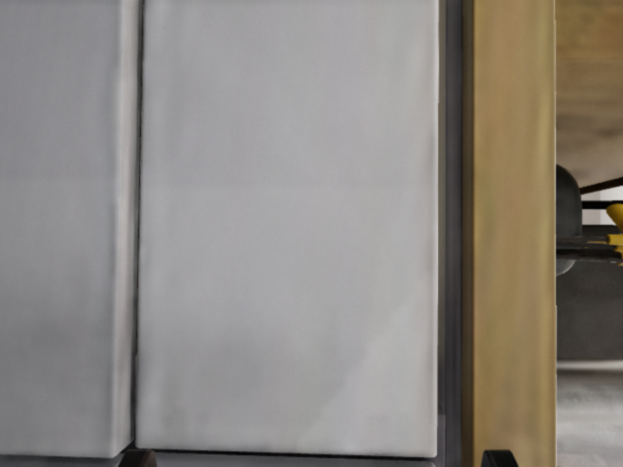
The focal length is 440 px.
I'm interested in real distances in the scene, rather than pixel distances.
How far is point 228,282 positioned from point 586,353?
21.92 inches

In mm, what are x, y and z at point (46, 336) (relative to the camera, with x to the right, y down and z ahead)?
(-119, 46, 201)

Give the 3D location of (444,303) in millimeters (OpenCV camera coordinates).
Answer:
(64, 33, 207)

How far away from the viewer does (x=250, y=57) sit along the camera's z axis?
20.6 centimetres

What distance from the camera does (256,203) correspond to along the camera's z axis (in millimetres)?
204

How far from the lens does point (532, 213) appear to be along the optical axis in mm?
186

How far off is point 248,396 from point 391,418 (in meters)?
0.066

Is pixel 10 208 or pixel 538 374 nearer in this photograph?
pixel 538 374

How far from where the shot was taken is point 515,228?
0.186 metres

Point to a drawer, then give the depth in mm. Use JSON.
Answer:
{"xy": [345, 293], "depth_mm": 199}

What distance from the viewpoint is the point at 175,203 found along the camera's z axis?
0.681 feet

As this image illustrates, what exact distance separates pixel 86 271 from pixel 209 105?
0.094m

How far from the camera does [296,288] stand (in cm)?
20.1

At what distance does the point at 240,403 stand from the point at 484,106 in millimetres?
173

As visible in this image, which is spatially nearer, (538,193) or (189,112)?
(538,193)

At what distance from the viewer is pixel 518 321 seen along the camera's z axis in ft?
0.608

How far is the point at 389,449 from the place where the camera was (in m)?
0.196
